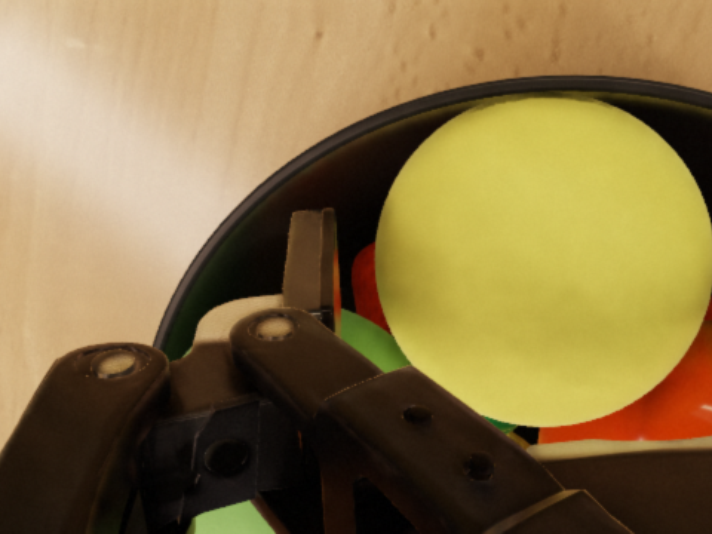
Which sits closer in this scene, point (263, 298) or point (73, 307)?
point (263, 298)

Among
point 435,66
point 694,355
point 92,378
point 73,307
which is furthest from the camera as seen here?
point 73,307

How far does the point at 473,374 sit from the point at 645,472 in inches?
2.10

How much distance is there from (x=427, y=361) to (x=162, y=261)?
12.0cm

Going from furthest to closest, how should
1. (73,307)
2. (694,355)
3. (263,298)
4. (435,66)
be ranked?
(73,307) > (435,66) > (694,355) > (263,298)

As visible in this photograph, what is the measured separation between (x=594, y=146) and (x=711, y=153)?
0.06 m

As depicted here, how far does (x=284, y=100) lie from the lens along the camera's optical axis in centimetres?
22.0

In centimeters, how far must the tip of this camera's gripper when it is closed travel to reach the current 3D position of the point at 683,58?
6.9

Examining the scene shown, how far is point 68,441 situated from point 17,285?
17.9 centimetres

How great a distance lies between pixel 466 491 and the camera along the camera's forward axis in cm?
7.6

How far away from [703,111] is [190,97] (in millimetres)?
127

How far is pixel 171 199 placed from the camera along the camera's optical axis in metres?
0.24

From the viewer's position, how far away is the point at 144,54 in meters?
0.22

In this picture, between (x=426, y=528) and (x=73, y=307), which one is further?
(x=73, y=307)

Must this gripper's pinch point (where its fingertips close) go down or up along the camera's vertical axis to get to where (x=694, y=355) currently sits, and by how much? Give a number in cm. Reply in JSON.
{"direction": "down", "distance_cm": 2.2}

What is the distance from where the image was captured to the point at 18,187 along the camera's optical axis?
0.24 meters

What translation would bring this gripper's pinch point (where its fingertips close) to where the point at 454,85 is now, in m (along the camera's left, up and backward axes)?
(0.007, 0.038, -0.047)

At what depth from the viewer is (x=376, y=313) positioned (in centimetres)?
19.3

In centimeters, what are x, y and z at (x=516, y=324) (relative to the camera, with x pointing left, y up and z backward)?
(-2.4, -0.8, -13.0)

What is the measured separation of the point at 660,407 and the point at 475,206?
55mm

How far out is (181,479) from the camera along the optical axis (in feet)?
0.35

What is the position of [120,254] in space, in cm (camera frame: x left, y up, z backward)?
(6.5, 0.3, -24.5)

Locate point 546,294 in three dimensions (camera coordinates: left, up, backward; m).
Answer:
(-0.028, -0.004, -0.128)

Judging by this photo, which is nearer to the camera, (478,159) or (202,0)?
(478,159)

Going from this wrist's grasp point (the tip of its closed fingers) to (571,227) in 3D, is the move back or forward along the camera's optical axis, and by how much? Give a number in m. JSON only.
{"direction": "back", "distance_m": 0.035}

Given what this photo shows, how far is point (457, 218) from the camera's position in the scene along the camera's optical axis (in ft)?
0.44

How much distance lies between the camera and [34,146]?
0.24 m
